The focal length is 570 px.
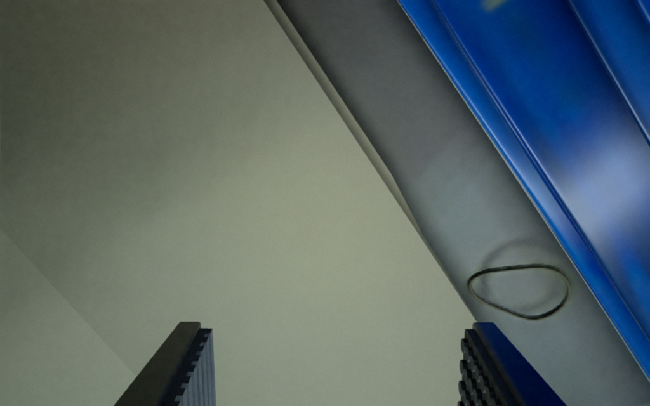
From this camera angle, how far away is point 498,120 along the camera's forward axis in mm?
209

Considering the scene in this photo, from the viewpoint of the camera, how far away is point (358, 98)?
0.734ft

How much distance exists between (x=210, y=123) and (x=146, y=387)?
0.13 meters

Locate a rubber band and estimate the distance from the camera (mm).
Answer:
(569,295), 251 mm

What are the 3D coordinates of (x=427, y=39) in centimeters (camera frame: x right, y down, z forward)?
(3.6, -5.7, 20.0)

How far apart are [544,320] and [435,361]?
0.05 m

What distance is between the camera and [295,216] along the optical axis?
0.23 m

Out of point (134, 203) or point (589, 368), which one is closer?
point (134, 203)

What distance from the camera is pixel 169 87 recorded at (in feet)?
0.69

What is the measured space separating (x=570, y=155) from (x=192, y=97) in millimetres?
135

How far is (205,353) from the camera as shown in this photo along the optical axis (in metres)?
0.12

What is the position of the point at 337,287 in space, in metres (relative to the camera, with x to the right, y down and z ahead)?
(0.005, 0.035, 0.237)

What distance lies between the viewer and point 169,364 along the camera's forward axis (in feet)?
0.36

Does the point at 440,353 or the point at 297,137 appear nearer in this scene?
the point at 297,137

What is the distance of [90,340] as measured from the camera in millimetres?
243

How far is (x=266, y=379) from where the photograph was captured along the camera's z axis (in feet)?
0.82

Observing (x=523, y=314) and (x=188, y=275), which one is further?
(x=523, y=314)

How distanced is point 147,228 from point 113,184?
0.02 metres
